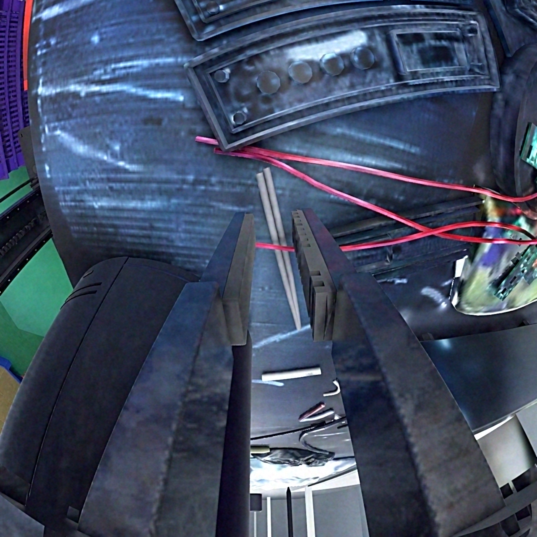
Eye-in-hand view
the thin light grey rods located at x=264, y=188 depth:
3.9 inches
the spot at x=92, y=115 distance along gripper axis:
0.3 inches
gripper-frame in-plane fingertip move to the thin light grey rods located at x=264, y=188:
0.2 inches left and 0.5 inches up
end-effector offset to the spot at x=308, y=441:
2.4 inches right, 14.3 inches down and 3.2 inches forward
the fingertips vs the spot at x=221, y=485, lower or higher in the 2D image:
higher
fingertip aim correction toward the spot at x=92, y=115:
2.9 inches left and 2.0 inches up
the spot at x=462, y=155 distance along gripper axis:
0.5 inches
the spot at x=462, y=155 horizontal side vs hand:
right
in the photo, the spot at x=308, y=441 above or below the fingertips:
below
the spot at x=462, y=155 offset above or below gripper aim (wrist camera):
1.4 inches up
